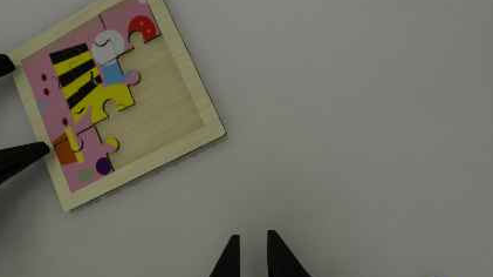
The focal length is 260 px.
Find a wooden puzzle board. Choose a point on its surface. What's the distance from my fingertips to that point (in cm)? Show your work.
Where the fingertips would meet: at (253, 244), depth ≈ 11.0 cm
Wooden puzzle board: at (170, 101), depth ≈ 15.1 cm
Forward = object depth - fingertip depth = 15.1 - 11.0 = 4.1 cm
Right of the fingertips ≈ -4.5 cm
Down from the fingertips ≈ -6.6 cm
Total distance = √(forward² + right² + down²) = √(4.1² + (-4.5)² + (-6.6)²) = 9.0 cm
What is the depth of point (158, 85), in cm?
15.3
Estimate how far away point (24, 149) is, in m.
0.141
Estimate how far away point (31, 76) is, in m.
0.163
